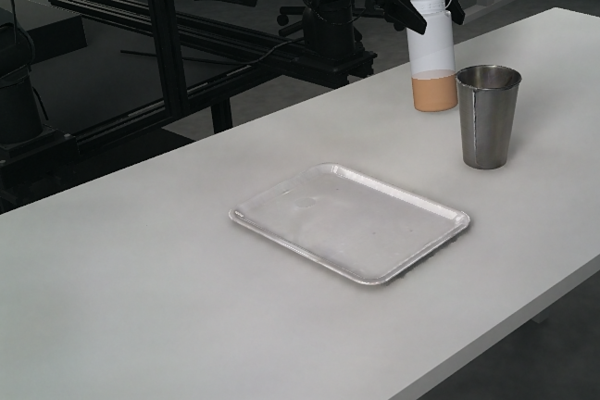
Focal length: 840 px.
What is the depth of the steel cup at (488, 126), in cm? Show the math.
Physical span ≈ 14.3 cm
Opposite edges: (488, 64), (488, 169)
Span in the image = 169 − 64 = 105 px
Depth = focal length × physical span / span in the image = 840 × 14.3 / 105 = 114.4 cm
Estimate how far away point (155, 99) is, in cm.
151.4
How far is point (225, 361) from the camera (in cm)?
82.0
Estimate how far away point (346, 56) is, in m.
1.53
